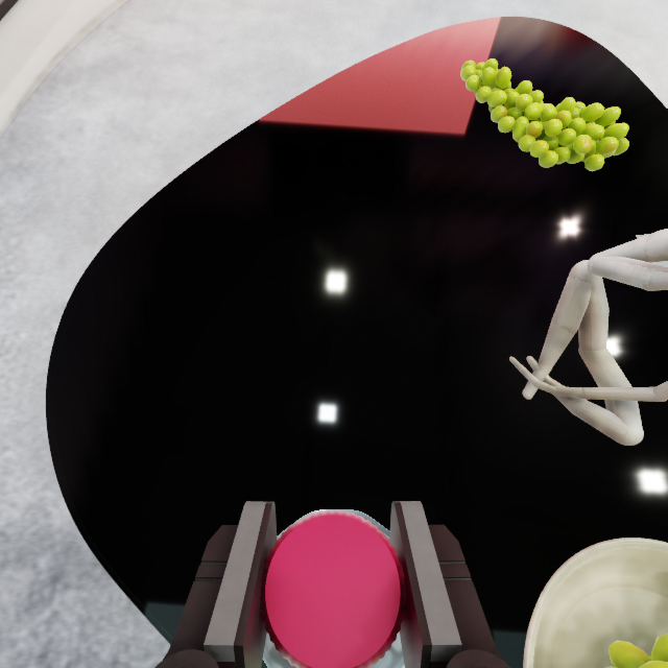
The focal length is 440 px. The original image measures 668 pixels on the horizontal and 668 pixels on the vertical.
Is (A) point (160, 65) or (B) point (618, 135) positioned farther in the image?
(A) point (160, 65)

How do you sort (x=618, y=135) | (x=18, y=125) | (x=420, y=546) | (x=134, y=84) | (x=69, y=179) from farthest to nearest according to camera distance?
(x=134, y=84) → (x=18, y=125) → (x=69, y=179) → (x=618, y=135) → (x=420, y=546)

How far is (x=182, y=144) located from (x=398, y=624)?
1261mm

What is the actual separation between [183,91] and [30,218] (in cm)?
56.4

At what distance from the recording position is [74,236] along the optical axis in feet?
3.224

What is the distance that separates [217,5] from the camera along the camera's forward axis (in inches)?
59.52

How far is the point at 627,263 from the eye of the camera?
1.051 feet

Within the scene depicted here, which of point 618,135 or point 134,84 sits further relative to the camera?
point 134,84

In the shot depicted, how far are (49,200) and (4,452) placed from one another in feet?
1.962

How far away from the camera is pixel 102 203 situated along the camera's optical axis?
103.6 centimetres

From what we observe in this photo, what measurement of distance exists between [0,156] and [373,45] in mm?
1112

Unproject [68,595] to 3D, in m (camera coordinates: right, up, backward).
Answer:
(-0.386, -0.380, -0.643)

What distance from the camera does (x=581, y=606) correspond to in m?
0.325

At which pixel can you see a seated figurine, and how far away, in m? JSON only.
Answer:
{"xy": [620, 412], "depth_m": 0.375}

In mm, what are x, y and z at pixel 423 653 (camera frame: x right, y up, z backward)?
(15, -54, -75)

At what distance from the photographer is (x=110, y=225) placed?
1001 mm

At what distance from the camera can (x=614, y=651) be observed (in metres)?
0.282

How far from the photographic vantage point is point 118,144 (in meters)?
1.141
